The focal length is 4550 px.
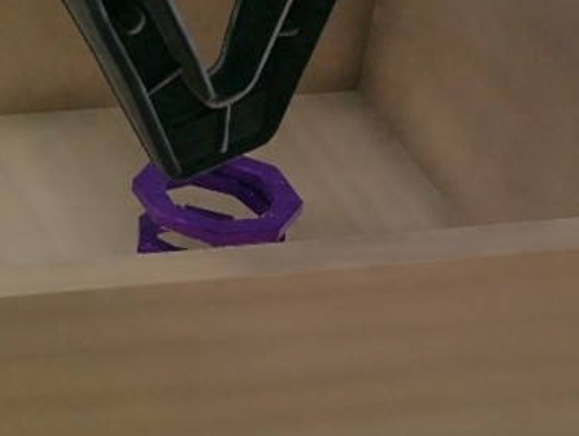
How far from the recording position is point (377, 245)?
529mm

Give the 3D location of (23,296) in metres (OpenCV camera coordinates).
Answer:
(-0.030, 0.009, 0.507)

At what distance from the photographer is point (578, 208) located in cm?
59.9

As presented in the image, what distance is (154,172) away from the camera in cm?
58.8

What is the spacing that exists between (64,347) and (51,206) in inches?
4.06

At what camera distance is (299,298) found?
523 mm

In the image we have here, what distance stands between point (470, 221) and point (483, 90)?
0.062 feet

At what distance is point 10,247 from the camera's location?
23.80 inches

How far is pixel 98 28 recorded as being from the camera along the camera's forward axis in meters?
0.496

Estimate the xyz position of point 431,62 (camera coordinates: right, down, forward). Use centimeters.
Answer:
(2.0, -2.2, 63.5)

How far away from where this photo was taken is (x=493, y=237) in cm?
53.5

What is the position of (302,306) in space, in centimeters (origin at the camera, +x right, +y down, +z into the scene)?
(0.1, 1.0, 52.4)

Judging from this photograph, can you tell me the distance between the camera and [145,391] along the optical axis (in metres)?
0.522

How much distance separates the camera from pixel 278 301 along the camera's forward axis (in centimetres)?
52.2

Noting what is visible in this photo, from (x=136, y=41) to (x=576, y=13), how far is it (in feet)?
0.332

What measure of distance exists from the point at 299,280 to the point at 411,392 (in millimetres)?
25
